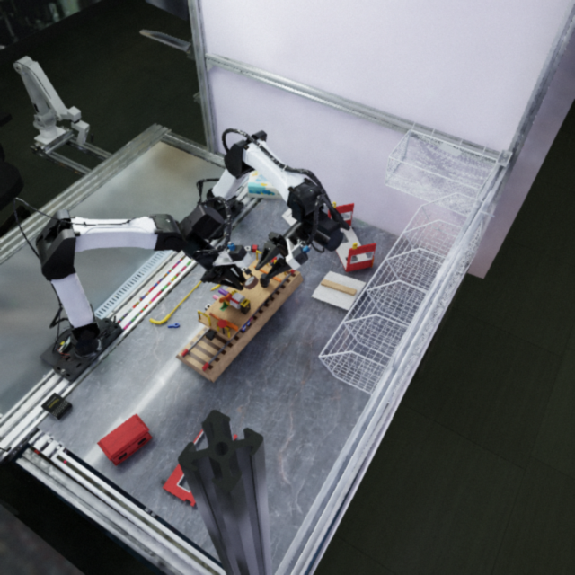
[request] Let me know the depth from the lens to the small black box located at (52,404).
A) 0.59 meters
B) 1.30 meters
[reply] B)
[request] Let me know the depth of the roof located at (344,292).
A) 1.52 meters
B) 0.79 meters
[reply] A)
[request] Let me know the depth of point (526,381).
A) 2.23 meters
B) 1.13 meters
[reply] A)
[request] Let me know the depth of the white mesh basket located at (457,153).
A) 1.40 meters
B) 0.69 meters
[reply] A)
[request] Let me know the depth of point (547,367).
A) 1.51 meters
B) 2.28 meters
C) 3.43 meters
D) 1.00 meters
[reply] B)
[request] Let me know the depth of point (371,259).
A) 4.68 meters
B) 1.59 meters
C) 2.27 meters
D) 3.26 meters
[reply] B)
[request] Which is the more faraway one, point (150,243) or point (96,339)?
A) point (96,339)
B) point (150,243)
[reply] A)
